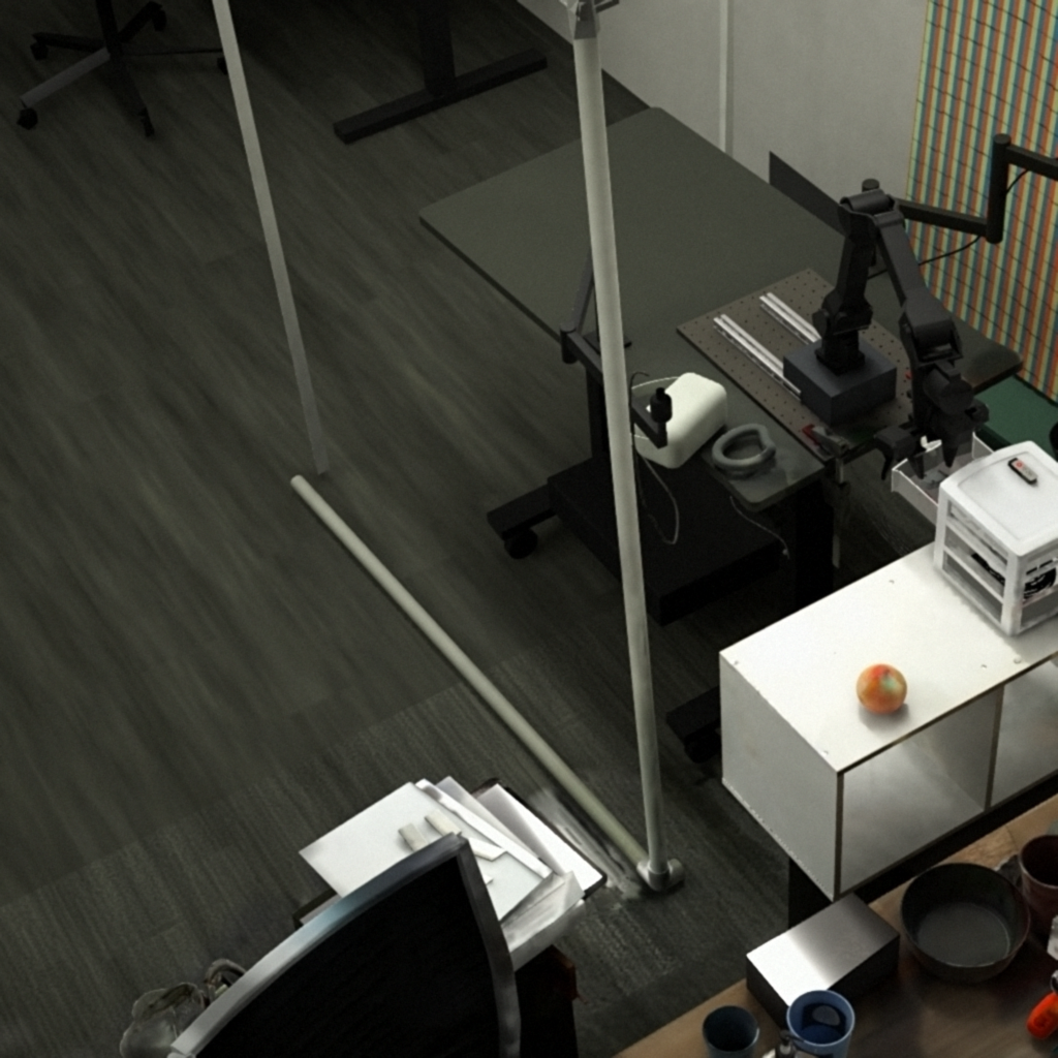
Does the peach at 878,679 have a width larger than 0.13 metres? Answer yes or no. no
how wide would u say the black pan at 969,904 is 0.18 metres
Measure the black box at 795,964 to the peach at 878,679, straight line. 0.47 metres
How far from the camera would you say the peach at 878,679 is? 3.16 metres
